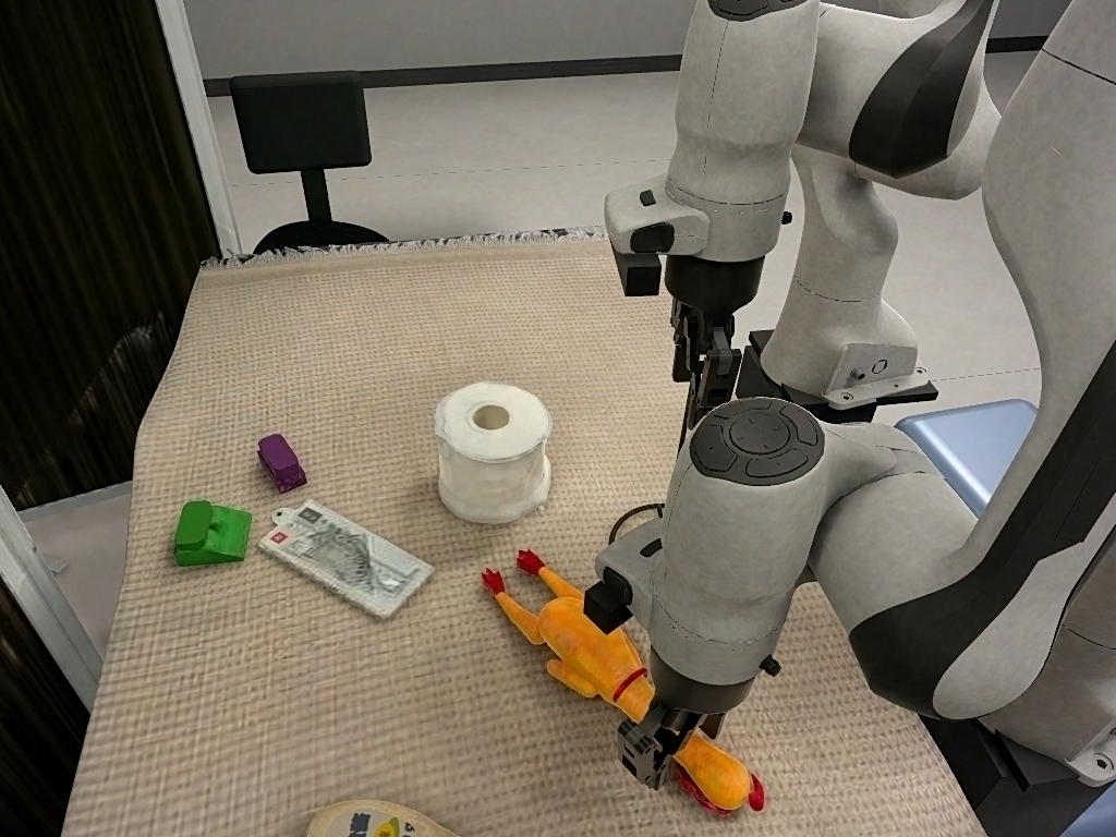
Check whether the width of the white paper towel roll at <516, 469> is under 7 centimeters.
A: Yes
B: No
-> B
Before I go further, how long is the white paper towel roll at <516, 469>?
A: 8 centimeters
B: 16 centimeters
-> B
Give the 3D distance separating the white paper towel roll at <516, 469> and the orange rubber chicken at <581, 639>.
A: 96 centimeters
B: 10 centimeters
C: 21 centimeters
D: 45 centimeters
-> C
